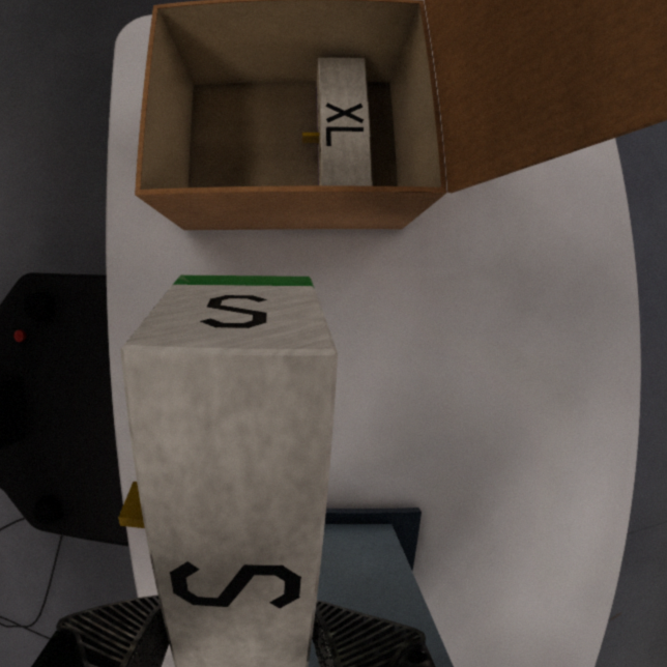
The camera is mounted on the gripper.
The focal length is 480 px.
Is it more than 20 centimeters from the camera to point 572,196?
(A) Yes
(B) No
(A) Yes
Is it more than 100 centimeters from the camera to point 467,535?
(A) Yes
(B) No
(B) No
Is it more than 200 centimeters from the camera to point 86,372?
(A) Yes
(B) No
(B) No
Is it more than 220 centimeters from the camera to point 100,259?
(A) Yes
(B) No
(B) No
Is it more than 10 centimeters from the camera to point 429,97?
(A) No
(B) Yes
(B) Yes
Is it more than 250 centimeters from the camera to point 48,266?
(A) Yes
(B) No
(B) No
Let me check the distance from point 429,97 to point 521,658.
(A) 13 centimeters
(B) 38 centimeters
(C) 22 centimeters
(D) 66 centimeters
(D) 66 centimeters
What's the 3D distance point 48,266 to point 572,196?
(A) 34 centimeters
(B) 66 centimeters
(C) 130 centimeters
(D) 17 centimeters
(C) 130 centimeters
